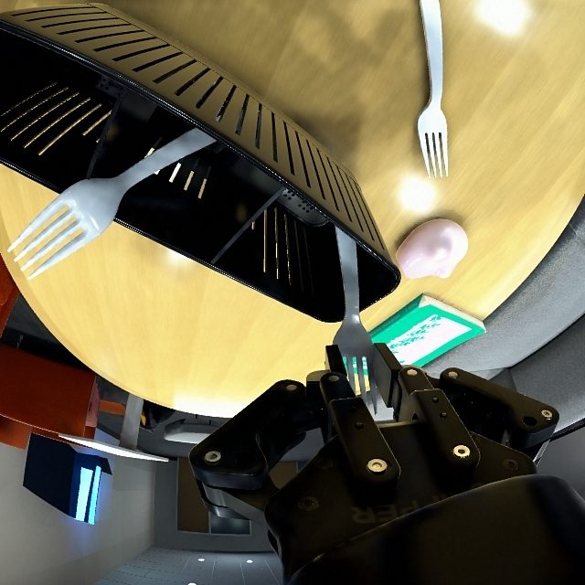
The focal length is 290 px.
The black utensil rack located at <253, 179> or the plastic utensil located at <353, 340>, farther from camera?
The plastic utensil
How far does the white fork located at <431, 18> lie from the point of view of this shot?
Roughly 113 millimetres
Quick one: depth of the point at <108, 60>?
Roughly 66 millimetres
The point at <3, 158> — depth?
Roughly 73 millimetres
In this picture, how far from the camera is the point at <290, 271>?
Roughly 187 millimetres
From where the camera stands, is the point at <267, 156> or the point at <387, 382> closer?
The point at <267, 156>
